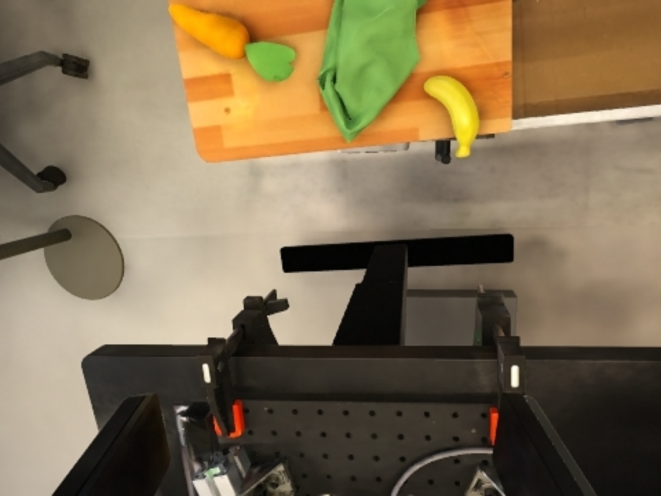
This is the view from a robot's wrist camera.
Of the yellow banana @ (460,113) and the grey cable @ (449,453), the one sitting further away is the yellow banana.
The estimated depth of the green cloth towel @ (366,59) from the camera is 43.5 cm.
The distance between the camera and the orange carrot @ (218,31) comes out to 45.2 cm.
The depth of the spot at pixel (15,163) is 113.4 cm.
